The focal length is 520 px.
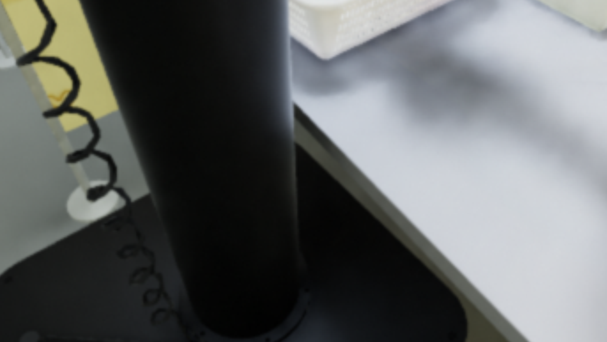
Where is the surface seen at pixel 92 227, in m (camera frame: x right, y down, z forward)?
(-0.361, 0.096, 0.890)

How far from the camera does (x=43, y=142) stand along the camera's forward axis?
1604mm

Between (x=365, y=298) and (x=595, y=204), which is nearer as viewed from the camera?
(x=595, y=204)

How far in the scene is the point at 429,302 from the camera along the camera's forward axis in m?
0.79

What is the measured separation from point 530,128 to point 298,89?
263 mm

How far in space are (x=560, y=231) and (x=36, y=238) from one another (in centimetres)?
130.3

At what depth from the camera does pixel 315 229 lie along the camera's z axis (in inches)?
34.68

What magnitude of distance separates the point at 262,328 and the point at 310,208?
0.793 ft

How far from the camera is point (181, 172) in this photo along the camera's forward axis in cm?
47.6

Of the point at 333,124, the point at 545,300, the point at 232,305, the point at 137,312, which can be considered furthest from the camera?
the point at 137,312

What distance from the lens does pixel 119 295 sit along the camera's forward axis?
0.81 meters

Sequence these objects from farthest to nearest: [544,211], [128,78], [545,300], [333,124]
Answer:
[333,124] → [544,211] → [545,300] → [128,78]

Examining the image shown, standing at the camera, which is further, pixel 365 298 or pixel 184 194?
pixel 365 298

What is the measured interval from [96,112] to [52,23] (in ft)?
2.87

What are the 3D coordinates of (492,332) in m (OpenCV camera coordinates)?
(0.424, 0.359, 1.191)

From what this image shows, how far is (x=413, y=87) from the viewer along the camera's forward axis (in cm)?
61.5

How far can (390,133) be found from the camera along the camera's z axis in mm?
566

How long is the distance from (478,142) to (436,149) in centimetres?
4.8

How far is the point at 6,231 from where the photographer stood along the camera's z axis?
138.9 centimetres

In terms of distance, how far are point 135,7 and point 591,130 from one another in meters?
0.48

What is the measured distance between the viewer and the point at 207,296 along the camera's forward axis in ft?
2.18

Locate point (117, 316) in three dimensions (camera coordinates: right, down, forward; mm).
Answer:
(-279, 217, 785)

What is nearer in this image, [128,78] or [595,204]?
[128,78]
